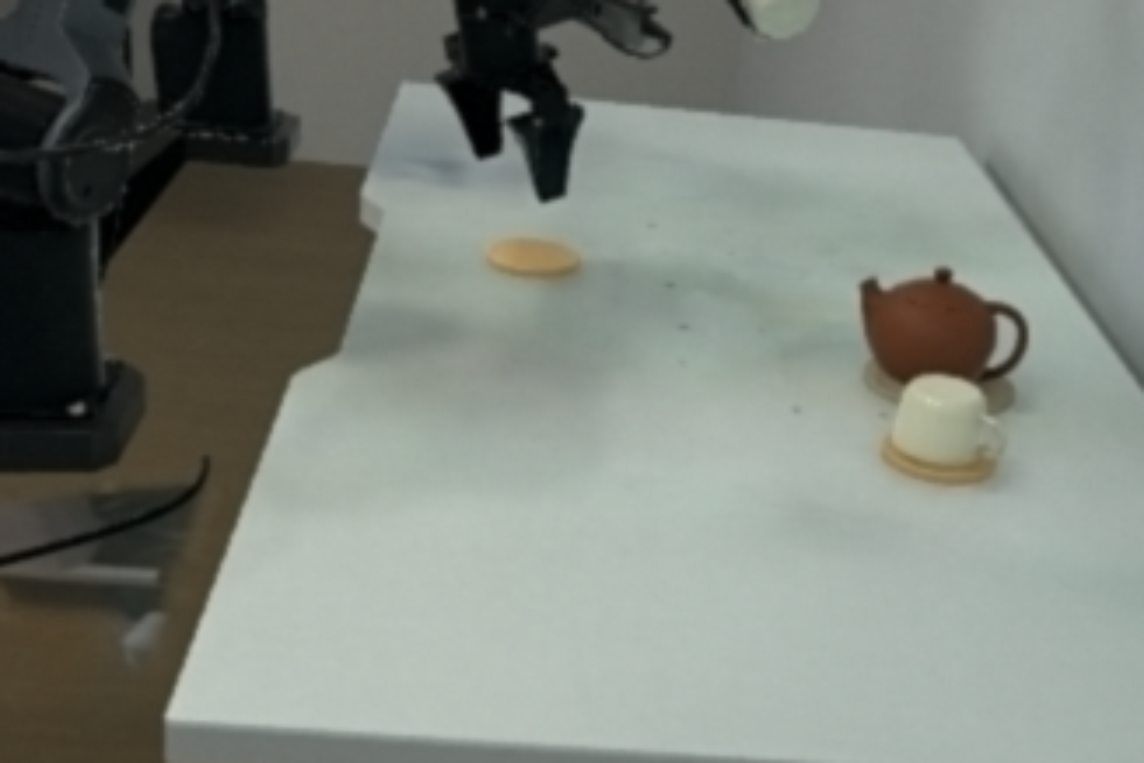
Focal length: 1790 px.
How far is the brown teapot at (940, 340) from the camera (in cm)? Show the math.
Actual size ≈ 11.0 cm
Edges: (864, 326), (1023, 356)
Apparent size = sqrt((1023 - 864)^2 + (356 - 326)^2) = 162 px
Depth = focal length * actual size / apparent size = 1790 * 11.0 / 162 = 121.5 cm
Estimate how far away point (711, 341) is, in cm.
127.6
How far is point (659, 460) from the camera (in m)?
1.084
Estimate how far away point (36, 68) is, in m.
0.918
